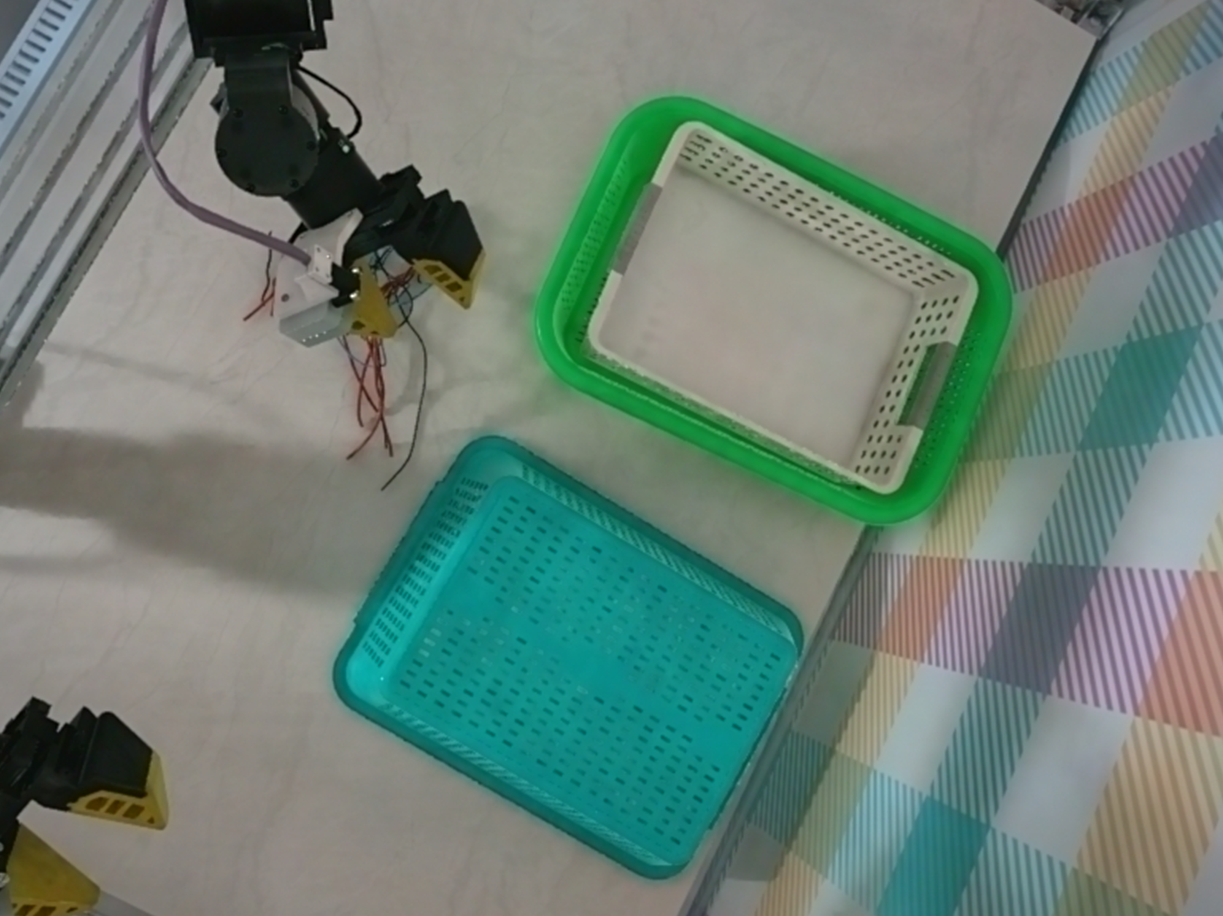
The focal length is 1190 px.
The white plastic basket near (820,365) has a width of 0.213 metres.
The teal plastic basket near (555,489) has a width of 0.340 metres.
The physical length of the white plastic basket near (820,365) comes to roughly 0.302 metres.
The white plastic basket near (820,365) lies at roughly 1.064 metres from the camera.
